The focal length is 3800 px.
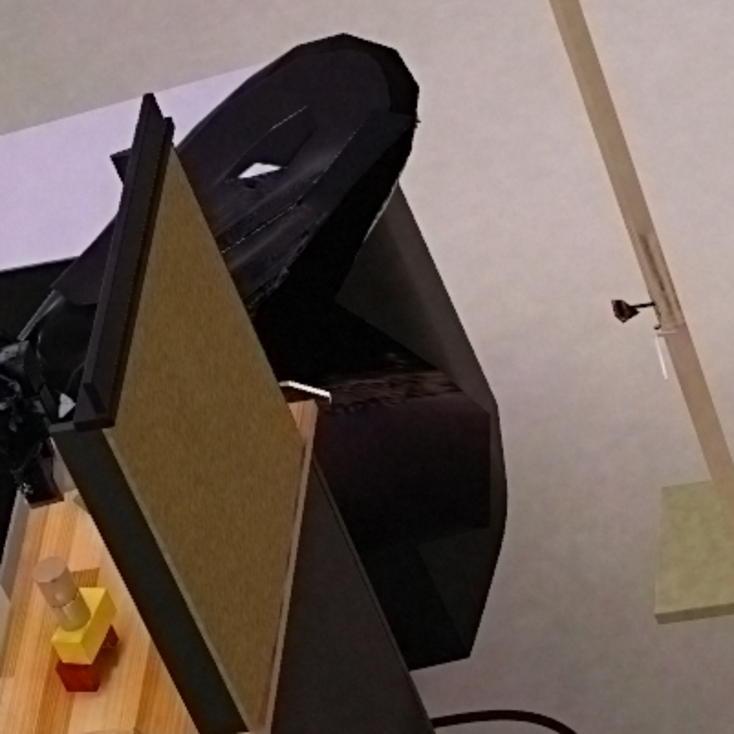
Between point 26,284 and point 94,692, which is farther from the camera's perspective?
point 26,284

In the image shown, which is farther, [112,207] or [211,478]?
[112,207]

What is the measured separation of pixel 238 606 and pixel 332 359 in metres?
0.513

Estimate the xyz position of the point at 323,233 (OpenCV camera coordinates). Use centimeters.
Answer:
(-4.1, -12.6, 357.1)

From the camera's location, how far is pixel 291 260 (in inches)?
137.79

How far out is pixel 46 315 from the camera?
140.55 inches

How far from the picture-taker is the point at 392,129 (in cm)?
363.8

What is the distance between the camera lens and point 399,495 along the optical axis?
3.663 m

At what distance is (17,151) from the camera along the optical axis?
386.8cm

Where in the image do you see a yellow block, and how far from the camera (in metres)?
(85, 652), 3.144 metres

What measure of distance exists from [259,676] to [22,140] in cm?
95.3

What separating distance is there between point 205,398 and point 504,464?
1.000 metres

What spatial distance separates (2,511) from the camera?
368.1 cm

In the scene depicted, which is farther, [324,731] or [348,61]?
[348,61]

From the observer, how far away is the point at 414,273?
3.837 meters

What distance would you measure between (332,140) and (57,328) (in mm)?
333

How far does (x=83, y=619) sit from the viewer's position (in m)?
3.143

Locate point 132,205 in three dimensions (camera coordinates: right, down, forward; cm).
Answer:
(-18.4, -12.7, 298.2)
